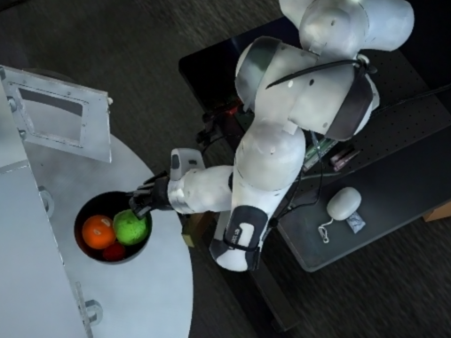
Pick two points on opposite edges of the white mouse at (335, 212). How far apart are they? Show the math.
Actual size ≈ 12.6 cm
Opposite edges: (319, 232), (356, 189)
Size in pixels = √((356 − 319)² + (232 − 189)²) = 57 px
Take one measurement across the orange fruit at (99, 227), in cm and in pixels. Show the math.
Actual size ≈ 7.2 cm
Opposite edges: (99, 215), (99, 249)
Size in pixels = 249 − 215 = 34 px
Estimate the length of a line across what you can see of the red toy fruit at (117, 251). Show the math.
Actual size ≈ 4.6 cm
Opposite edges: (104, 251), (125, 251)
Size in pixels = 125 − 104 = 21 px
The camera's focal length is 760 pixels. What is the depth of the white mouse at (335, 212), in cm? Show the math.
Distance = focal length × actual size ÷ size in pixels = 760 × 12.6 ÷ 57 = 168.0 cm
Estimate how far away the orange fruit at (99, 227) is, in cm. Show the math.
Distance = focal length × actual size ÷ size in pixels = 760 × 7.2 ÷ 34 = 160.9 cm
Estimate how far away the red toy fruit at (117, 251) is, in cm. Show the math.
Distance = focal length × actual size ÷ size in pixels = 760 × 4.6 ÷ 21 = 166.5 cm
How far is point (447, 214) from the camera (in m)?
2.640
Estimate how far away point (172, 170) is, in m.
1.513
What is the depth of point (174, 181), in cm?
150.0
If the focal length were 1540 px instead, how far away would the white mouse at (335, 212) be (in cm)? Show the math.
Distance = focal length × actual size ÷ size in pixels = 1540 × 12.6 ÷ 57 = 340.4 cm
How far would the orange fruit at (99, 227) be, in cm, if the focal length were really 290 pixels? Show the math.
Distance = focal length × actual size ÷ size in pixels = 290 × 7.2 ÷ 34 = 61.4 cm
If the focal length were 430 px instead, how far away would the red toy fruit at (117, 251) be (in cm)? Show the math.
Distance = focal length × actual size ÷ size in pixels = 430 × 4.6 ÷ 21 = 94.2 cm
